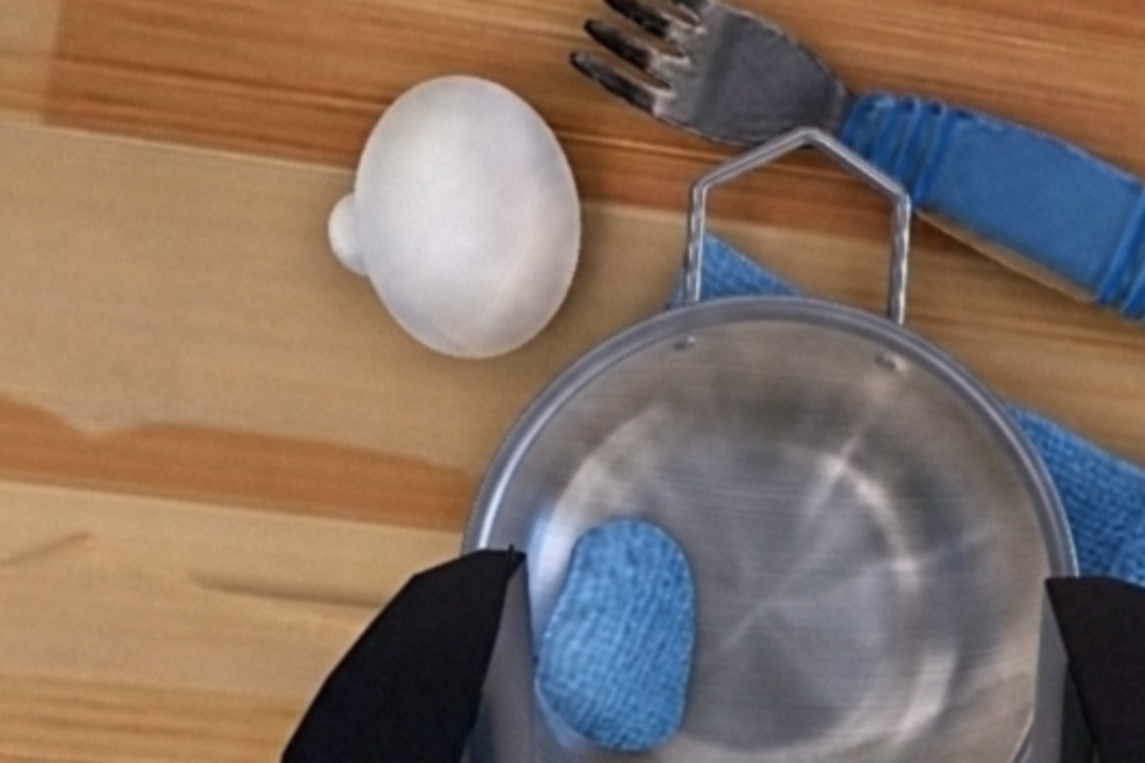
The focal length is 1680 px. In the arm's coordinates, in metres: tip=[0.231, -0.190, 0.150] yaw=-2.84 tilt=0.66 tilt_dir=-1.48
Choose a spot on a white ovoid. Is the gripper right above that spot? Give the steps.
White ovoid: at (488, 166)
Spot straight below the gripper: (677, 666)
Offset right in the picture ≈ -0.034 m
Offset up in the picture ≈ 0.077 m
Picture right, in the arm's axes = (cos(yaw), sin(yaw)) = (cos(-2.84), sin(-2.84)) = (-0.955, -0.297)
Picture up, in the arm's axes = (-sin(yaw), cos(yaw)) = (0.297, -0.955)
Move = offset right · picture right + offset up · picture up = -0.034 · (-0.955, -0.297) + 0.077 · (0.297, -0.955) = (0.055, -0.063) m
New position = tip + move = (0.231, -0.190) + (0.055, -0.063) = (0.286, -0.253) m
Distance to move = √(0.055² + (-0.063)²) = 0.084 m
Lined up (within 0.02 m)? 0.084 ≥ 0.02, so no
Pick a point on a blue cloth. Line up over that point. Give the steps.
Blue cloth: at (641, 620)
Spot straight below the gripper: (677, 666)
Offset right in the picture ≈ -0.007 m
Offset up in the picture ≈ 0.008 m
Picture right, in the arm's axes = (cos(yaw), sin(yaw)) = (cos(-2.84), sin(-2.84)) = (-0.955, -0.297)
Picture up, in the arm's axes = (-sin(yaw), cos(yaw)) = (0.297, -0.955)
Move = offset right · picture right + offset up · picture up = -0.007 · (-0.955, -0.297) + 0.008 · (0.297, -0.955) = (0.009, -0.006) m
New position = tip + move = (0.231, -0.190) + (0.009, -0.006) = (0.240, -0.196) m
Distance to move = √(0.009² + (-0.006)²) = 0.011 m
Lined up before the move (within 0.02 m)? 0.011 < 0.02, so yes
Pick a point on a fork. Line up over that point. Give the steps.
Fork: at (974, 155)
Spot straight below the gripper: (677, 666)
Offset right in the picture ≈ 0.051 m
Offset up in the picture ≈ 0.091 m
Picture right, in the arm's axes = (cos(yaw), sin(yaw)) = (cos(-2.84), sin(-2.84)) = (-0.955, -0.297)
Picture up, in the arm's axes = (-sin(yaw), cos(yaw)) = (0.297, -0.955)
Move = offset right · picture right + offset up · picture up = 0.051 · (-0.955, -0.297) + 0.091 · (0.297, -0.955) = (-0.022, -0.102) m
New position = tip + move = (0.231, -0.190) + (-0.022, -0.102) = (0.209, -0.292) m
Distance to move = √((-0.022)² + (-0.102)²) = 0.104 m
Lined up before the move (within 0.02 m)? 0.104 ≥ 0.02, so no
